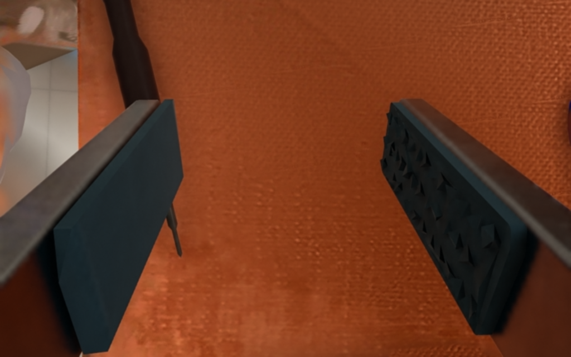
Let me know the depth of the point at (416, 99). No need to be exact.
Around 9cm.
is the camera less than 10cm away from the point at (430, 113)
yes
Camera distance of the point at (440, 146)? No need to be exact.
Estimated at 7cm.
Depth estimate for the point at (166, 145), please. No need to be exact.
Looks like 8cm.
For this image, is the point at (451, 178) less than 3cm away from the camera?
no
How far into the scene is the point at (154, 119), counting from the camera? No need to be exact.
The camera is 8cm from the point at (154, 119).
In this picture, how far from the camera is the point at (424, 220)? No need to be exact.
It's roughly 7cm from the lens.
